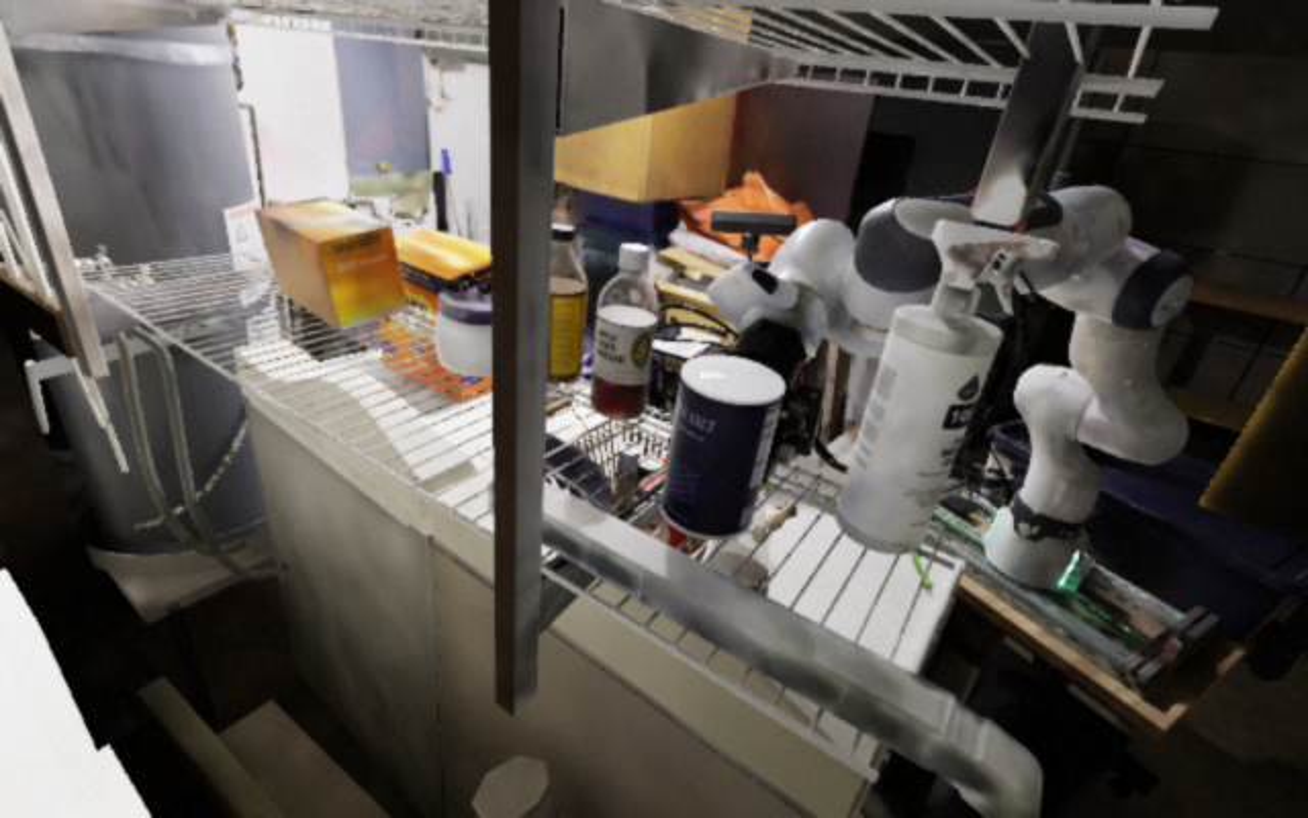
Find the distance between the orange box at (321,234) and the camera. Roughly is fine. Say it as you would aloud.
eighty centimetres
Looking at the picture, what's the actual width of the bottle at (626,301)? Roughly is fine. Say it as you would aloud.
six centimetres
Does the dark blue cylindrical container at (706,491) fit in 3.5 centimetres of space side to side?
no
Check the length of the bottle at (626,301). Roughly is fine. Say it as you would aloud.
seventeen centimetres
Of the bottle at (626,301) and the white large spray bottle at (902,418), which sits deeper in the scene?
the bottle
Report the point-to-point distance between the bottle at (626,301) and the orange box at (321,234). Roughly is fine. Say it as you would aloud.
forty-four centimetres
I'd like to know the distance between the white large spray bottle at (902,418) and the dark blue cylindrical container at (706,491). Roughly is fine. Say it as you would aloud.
seventeen centimetres
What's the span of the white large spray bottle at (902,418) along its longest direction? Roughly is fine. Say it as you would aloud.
twenty-one centimetres
